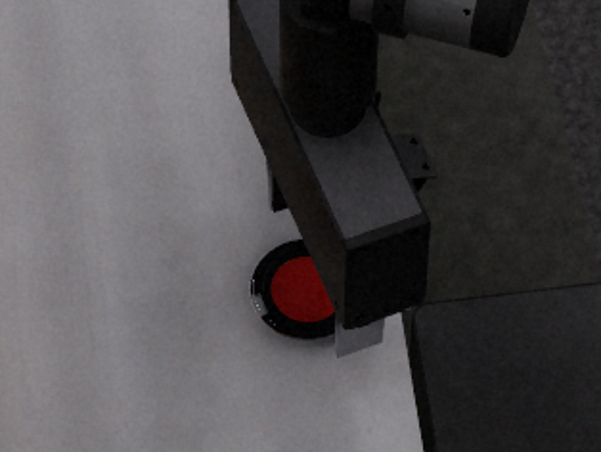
Please compute the straight-line distance between the surface at x=58, y=424 and the surface at x=98, y=242. -> Around 0.4ft, point to point.
Give me the range from the camera to the surface at x=561, y=169. -> It's roughly 9.3ft from the lens.
Which is closer to the camera if you compare the surface at x=594, y=359 and the surface at x=582, y=14? -> It's the surface at x=594, y=359.
Where along the depth axis is the surface at x=408, y=152, counting from the camera? -> I'd say 6.4ft.
